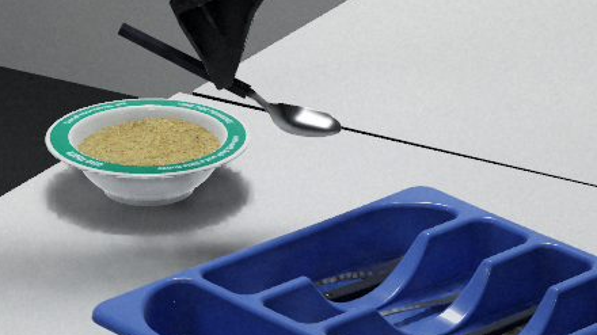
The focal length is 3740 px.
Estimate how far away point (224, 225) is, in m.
2.99
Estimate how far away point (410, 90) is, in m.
3.26
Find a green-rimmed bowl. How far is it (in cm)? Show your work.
Position in the image: (238, 136)
Endpoints: (50, 152), (242, 152)
Size in pixels = 242 - 50 = 192 px
True size ≈ 15.5 cm
Depth = focal length * true size / size in pixels = 3740 * 15.5 / 192 = 301.9 cm
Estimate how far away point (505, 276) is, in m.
2.82
